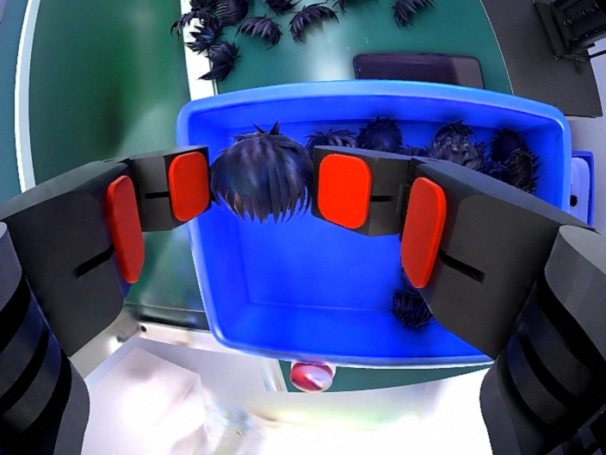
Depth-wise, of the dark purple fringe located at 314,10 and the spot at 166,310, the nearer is the dark purple fringe located at 314,10.
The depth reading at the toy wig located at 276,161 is 12.6 cm.
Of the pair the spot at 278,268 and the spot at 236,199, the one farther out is the spot at 278,268.
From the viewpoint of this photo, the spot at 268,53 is 28.3 cm away.
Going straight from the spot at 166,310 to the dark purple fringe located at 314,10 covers 59.8 cm.
